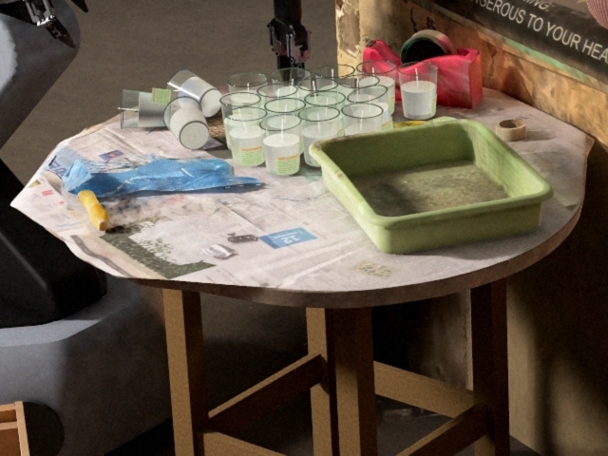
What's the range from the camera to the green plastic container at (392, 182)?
approx. 14.1 ft
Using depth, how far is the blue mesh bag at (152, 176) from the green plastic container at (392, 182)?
approx. 1.3 ft
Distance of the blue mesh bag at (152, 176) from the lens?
approx. 14.4 ft
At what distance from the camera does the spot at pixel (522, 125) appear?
approx. 14.6 ft
